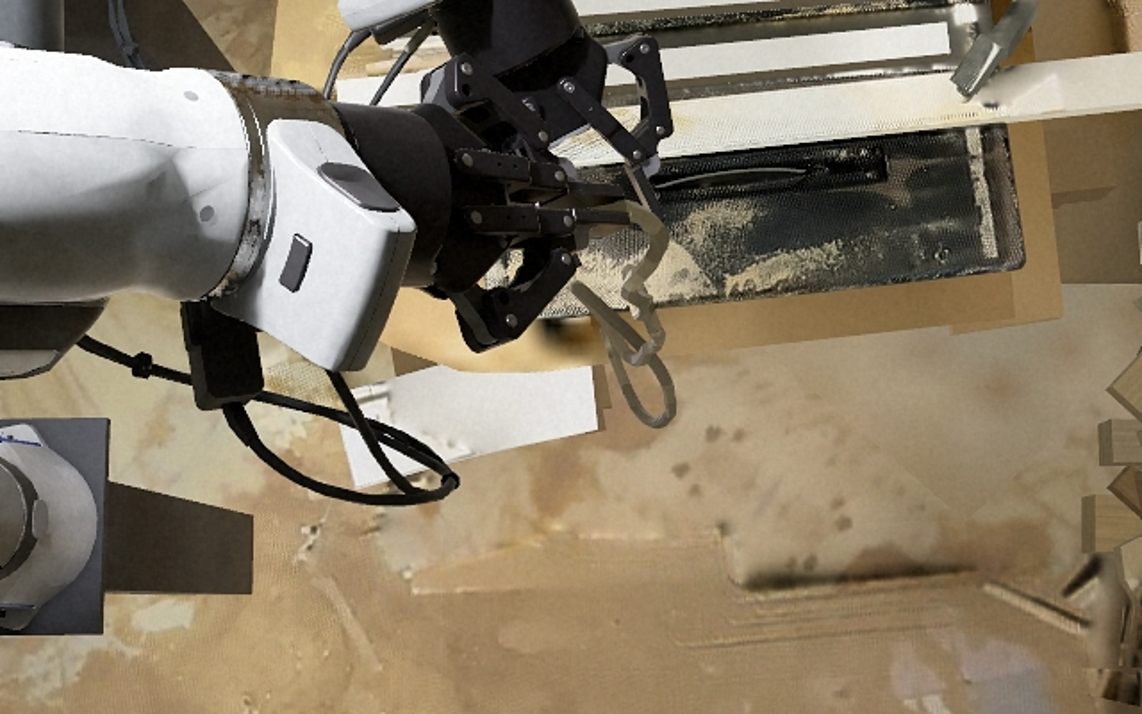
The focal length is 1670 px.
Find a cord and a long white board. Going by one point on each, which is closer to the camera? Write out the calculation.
Cord: pixel (655, 227), depth ≈ 81.4 cm
Long white board: pixel (1100, 93), depth ≈ 154.4 cm
Depths: 81.4 < 154.4
Closer to the camera: cord
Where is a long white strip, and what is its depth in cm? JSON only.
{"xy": [932, 47], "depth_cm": 154.7}
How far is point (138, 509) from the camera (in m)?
1.85
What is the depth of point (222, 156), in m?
0.59
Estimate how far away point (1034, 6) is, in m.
1.53
